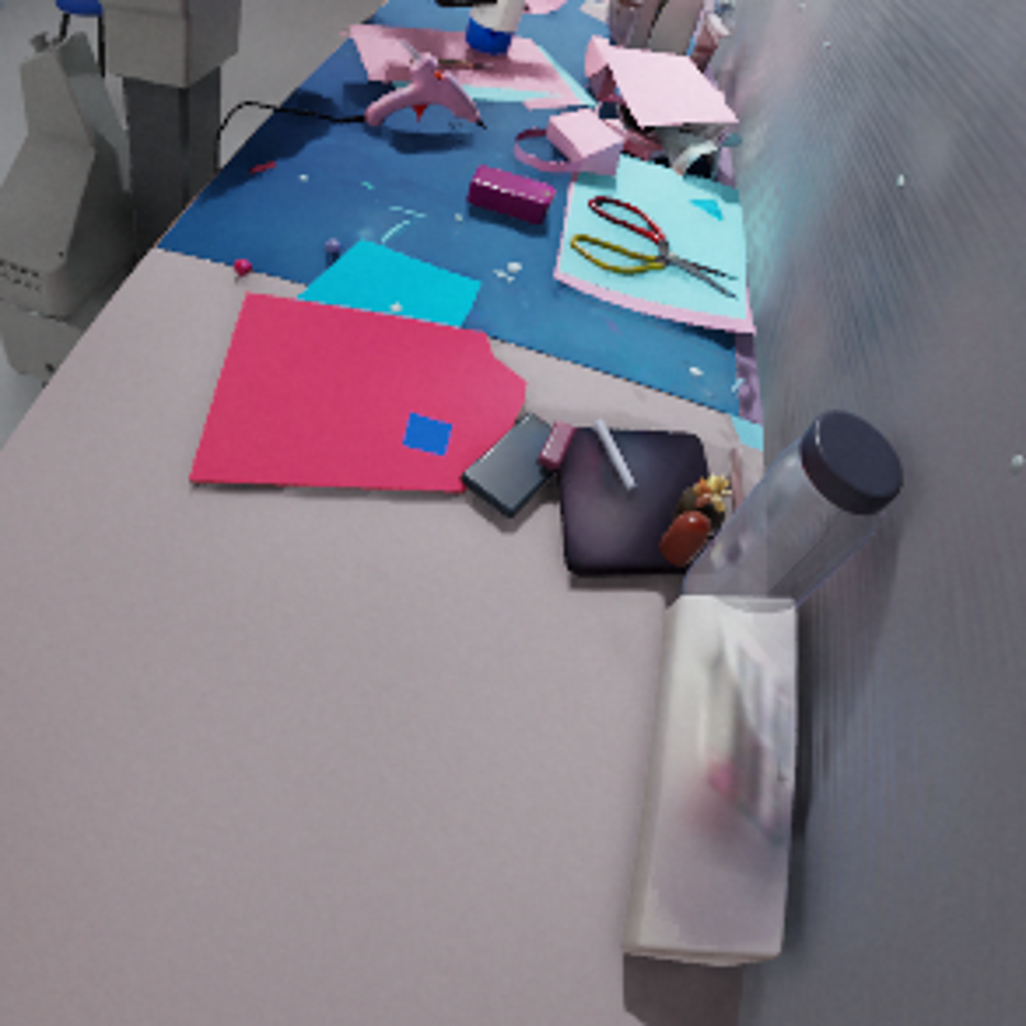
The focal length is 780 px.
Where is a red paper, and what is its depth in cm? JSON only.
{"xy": [288, 397], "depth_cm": 58.7}
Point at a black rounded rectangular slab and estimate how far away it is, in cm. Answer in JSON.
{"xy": [611, 534], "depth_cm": 55.8}
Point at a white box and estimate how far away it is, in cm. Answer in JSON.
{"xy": [702, 915], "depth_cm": 37.6}
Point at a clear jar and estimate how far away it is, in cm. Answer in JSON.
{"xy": [740, 565], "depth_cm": 47.5}
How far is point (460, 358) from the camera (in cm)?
64.6
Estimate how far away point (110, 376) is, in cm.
57.7
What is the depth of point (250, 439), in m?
0.558
